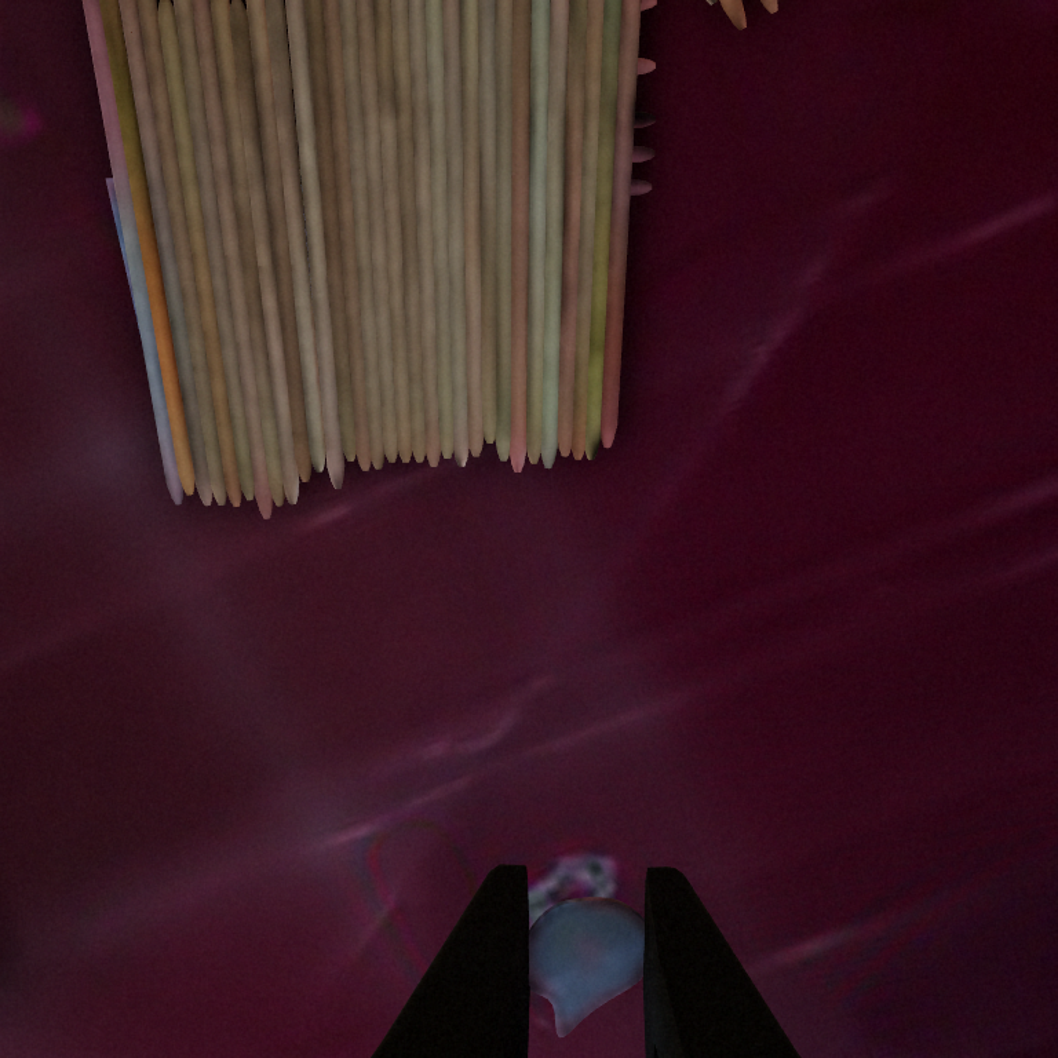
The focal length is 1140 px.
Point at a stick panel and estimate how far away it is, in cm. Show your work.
Position in the image: (250, 305)
Edge pixels: (123, 259), (626, 259)
Apparent size = 626 − 123 = 503 px
True size ≈ 5.8 cm
Distance from the camera = focal length × true size / apparent size = 1140 × 5.8 / 503 = 13.1 cm
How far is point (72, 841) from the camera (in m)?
0.158
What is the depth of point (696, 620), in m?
0.146
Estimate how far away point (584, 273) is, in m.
0.131
